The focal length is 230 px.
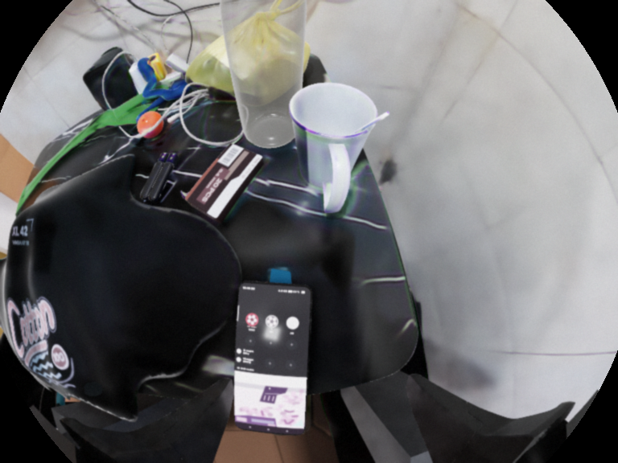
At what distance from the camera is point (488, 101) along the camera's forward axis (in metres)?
0.323

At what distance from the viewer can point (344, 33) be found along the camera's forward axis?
359 mm

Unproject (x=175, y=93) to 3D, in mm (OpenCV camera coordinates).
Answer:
(-246, -253, 314)

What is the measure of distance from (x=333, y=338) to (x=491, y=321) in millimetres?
492

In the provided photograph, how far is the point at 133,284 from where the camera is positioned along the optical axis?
199 millimetres

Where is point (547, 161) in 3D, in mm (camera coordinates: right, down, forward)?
(415, -122, 225)

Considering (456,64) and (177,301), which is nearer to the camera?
(177,301)

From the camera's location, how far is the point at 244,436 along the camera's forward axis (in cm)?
62.5

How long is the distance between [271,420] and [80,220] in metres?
0.343

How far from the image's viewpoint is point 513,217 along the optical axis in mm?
335

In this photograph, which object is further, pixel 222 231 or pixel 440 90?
pixel 440 90

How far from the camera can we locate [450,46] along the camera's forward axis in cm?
35.2

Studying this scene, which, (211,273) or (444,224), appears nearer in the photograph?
(211,273)

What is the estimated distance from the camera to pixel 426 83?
0.499 m

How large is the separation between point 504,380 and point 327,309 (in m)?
0.565

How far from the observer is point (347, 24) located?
33.7cm

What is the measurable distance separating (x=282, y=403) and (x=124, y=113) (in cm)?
53.4
